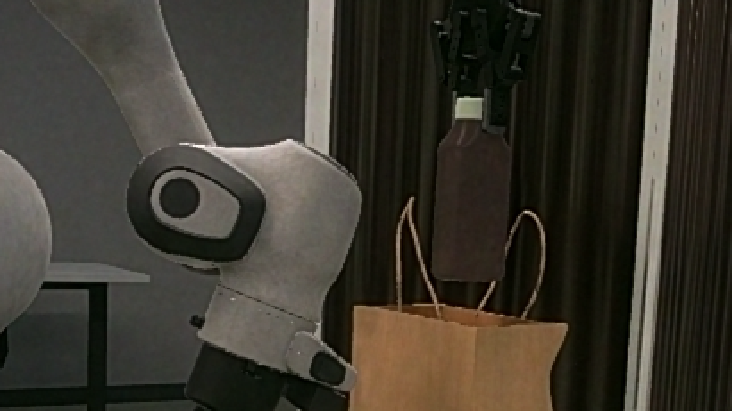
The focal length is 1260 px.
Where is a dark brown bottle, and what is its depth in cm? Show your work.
Pixel: (463, 184)
Opposite edges: (467, 280), (476, 118)
Span in the image = √((476 - 467)² + (280 - 118)²) = 162 px
Actual span ≈ 14.3 cm
Depth = focal length × actual span / span in the image = 1260 × 14.3 / 162 = 111.2 cm
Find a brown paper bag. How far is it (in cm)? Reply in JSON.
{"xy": [440, 381], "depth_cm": 110.0}
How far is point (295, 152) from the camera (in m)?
1.005
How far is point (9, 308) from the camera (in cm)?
61.1
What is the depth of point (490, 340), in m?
1.064
